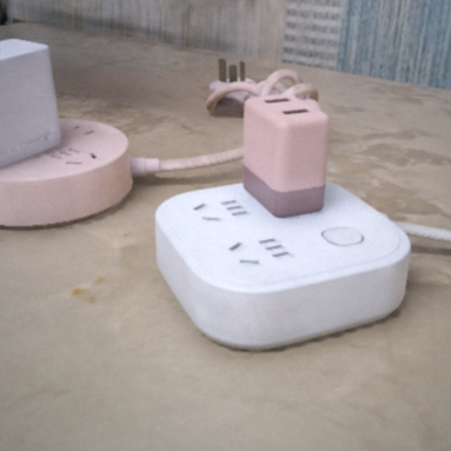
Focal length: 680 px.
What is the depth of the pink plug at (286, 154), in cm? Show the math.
Actual span ≈ 5.8 cm
Edge pixels: (285, 217), (287, 94)
Apparent span = sqrt((287 - 285)^2 + (217 - 94)^2) = 123 px
Distance = focal length * actual span / apparent span = 680 * 5.8 / 123 = 32.1 cm
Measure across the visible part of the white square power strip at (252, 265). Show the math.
Actual span ≈ 10.6 cm
Edge pixels: (159, 267), (408, 263)
Apparent span = sqrt((408 - 159)^2 + (267 - 263)^2) = 249 px
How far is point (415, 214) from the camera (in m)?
0.384
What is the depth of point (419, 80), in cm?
67.4
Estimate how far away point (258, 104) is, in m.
0.305
